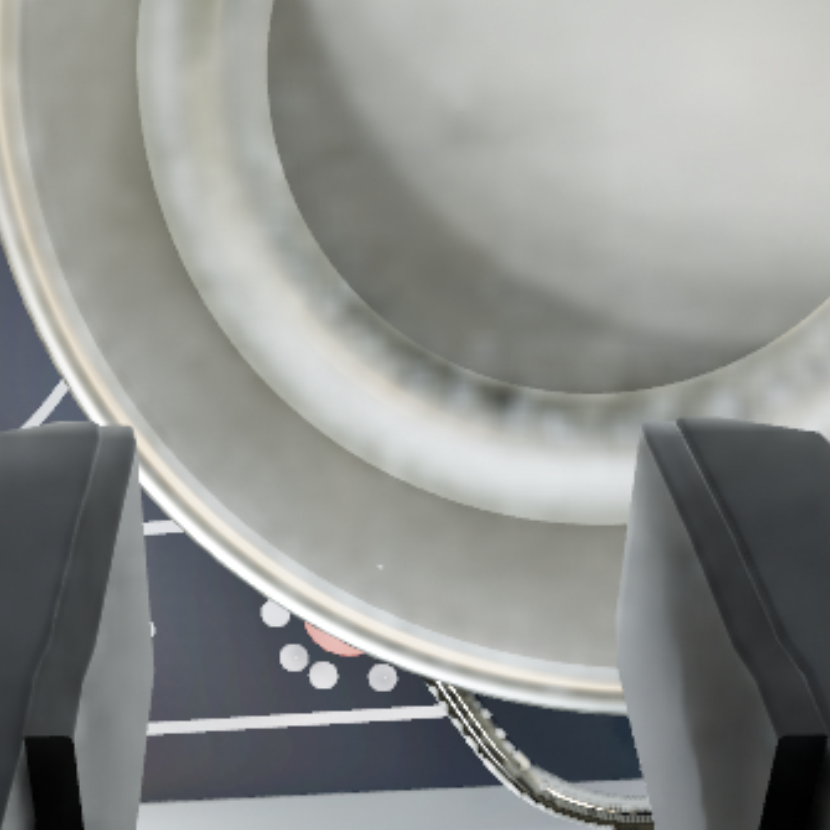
How far to the left or right of where the gripper is pointing is the point at (313,618)?
left: 6 mm
What is the distance that the fingertips are from the point at (276,506)?
[a] 37 mm
[b] 60 mm
[c] 96 mm
a
Can you tell how far the point at (313,618) is from the camera?
[a] 497 mm
[b] 259 mm
[c] 135 mm
[d] 70 mm
c
In the image seen by the wrist camera, must the arm shift upward or downward to aim at the point at (313,618)?
[a] down
[b] up
a
